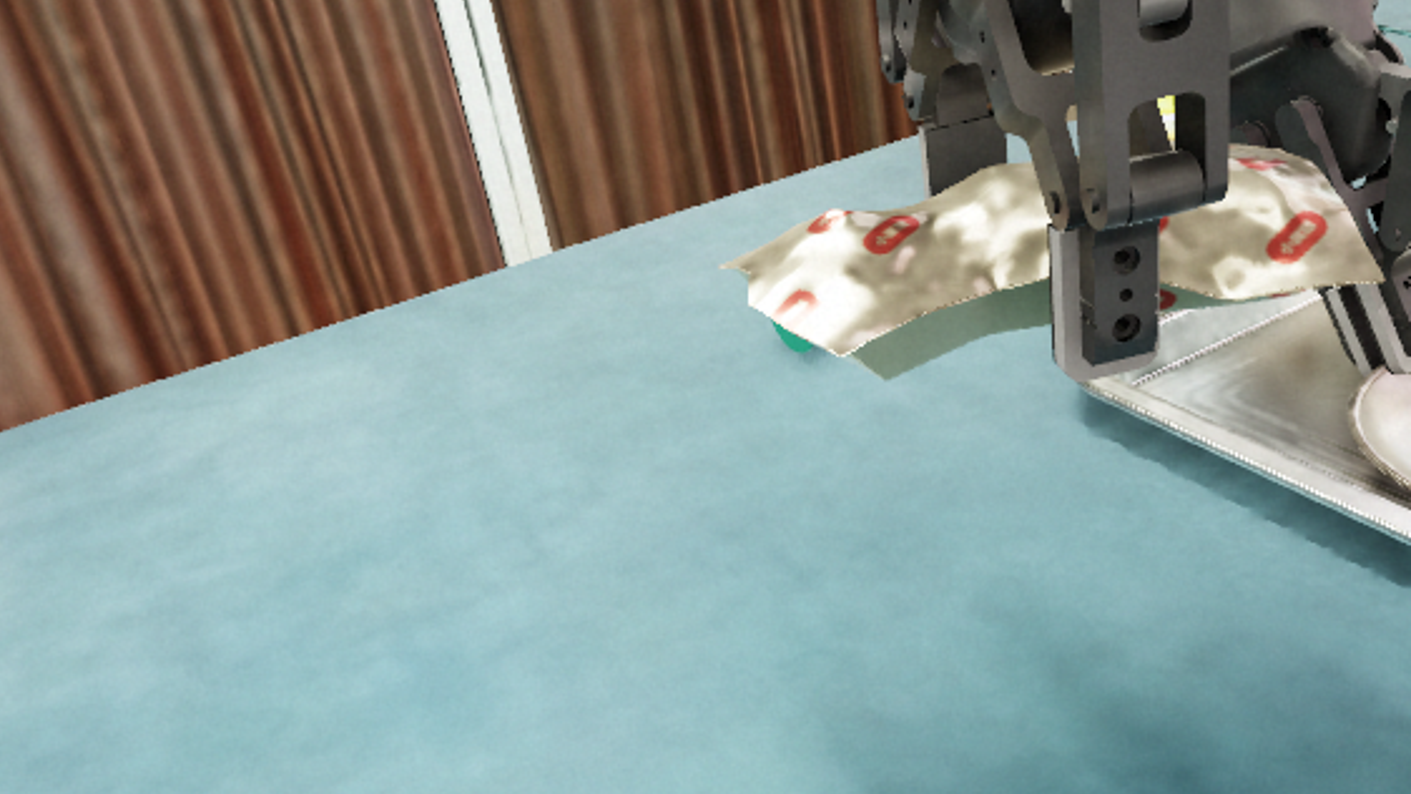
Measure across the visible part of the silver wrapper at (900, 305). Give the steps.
True span: about 4.0 cm
Opposite edges: (874, 211), (918, 366)
Span in the image = sqrt((918 - 874)^2 + (366 - 211)^2) = 161 px
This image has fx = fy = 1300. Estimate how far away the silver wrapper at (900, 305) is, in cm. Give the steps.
Distance from the camera = focal length * true span / span in the image = 1300 * 4.0 / 161 = 32.3 cm
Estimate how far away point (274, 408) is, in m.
0.687
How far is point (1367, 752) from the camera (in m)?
0.352
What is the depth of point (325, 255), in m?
0.848
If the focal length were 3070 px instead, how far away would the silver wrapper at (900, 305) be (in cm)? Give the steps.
Distance from the camera = focal length * true span / span in the image = 3070 * 4.0 / 161 = 76.3 cm
